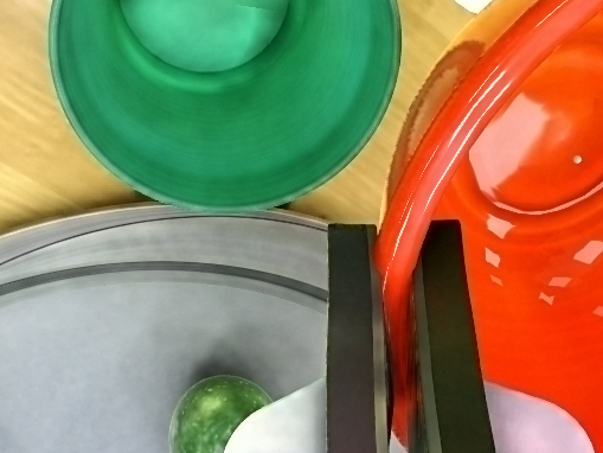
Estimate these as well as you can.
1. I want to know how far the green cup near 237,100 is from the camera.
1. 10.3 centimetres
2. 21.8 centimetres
2
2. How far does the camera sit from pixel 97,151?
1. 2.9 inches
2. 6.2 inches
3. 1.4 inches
2
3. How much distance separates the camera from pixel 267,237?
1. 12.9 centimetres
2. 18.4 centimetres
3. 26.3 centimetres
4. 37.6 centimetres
3
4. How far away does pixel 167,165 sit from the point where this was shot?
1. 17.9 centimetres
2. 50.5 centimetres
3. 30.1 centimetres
1
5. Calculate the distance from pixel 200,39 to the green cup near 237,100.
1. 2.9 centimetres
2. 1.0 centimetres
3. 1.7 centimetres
1
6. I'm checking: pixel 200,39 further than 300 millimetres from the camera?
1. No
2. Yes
1
